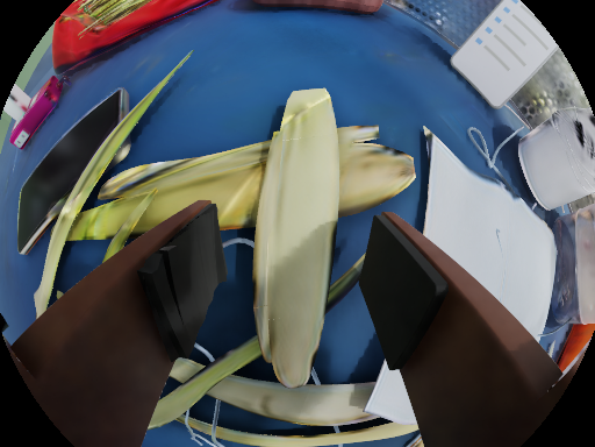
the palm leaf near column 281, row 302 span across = 3.0 cm
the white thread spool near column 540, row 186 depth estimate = 9.8 cm
